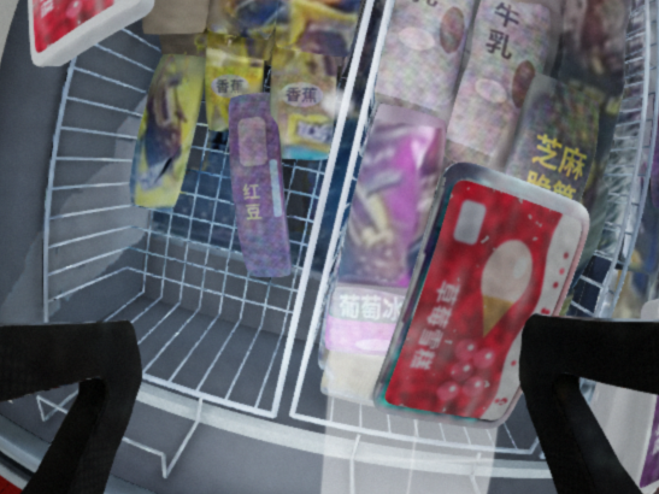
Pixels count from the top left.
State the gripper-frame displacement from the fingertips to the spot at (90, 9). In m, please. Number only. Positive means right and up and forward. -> [-0.092, +0.104, +0.063]
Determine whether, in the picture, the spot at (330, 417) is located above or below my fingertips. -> below
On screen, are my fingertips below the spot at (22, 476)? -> no
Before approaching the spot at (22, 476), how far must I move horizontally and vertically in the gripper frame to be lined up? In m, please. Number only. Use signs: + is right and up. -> [-0.257, -0.196]
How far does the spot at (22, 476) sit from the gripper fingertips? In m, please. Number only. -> 0.336
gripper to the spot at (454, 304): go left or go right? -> right
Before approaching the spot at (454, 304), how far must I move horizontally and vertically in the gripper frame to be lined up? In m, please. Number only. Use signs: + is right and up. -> [+0.044, -0.011]
